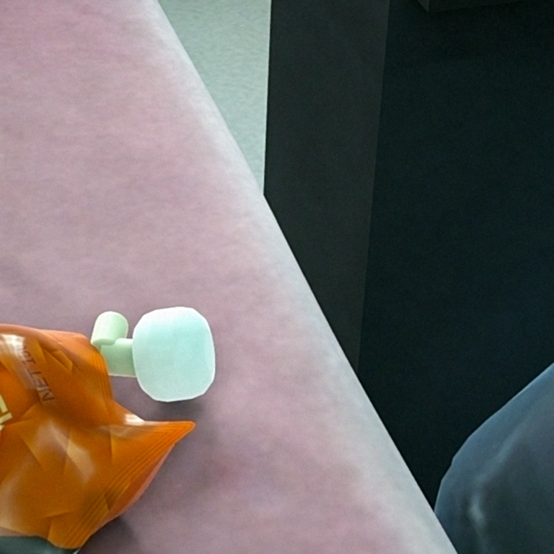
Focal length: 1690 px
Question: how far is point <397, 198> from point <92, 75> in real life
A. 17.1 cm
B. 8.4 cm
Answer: A

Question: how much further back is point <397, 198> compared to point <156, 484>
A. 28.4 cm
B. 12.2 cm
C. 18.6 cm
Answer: A

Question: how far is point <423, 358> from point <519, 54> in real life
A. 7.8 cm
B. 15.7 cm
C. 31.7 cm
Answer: B

